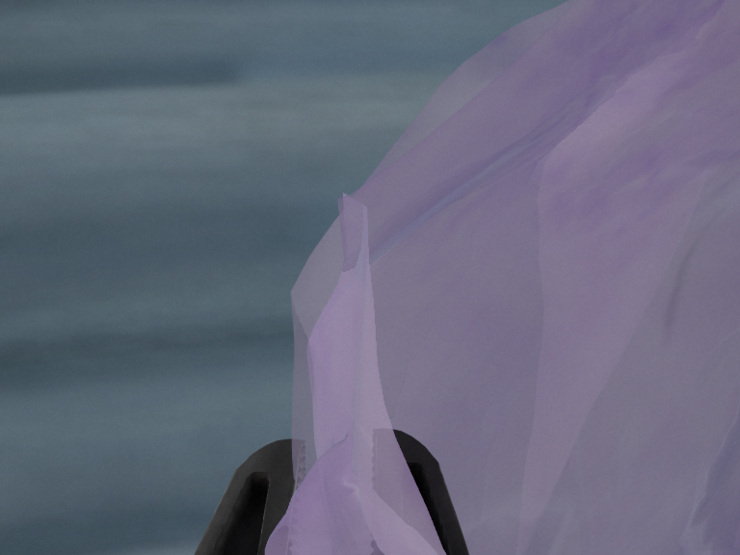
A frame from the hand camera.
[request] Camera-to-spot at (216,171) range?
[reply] roughly 56.9 cm
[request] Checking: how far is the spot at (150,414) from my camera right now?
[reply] roughly 60.7 cm
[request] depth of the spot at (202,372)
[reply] roughly 63.8 cm
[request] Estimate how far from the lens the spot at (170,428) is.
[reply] roughly 60.0 cm
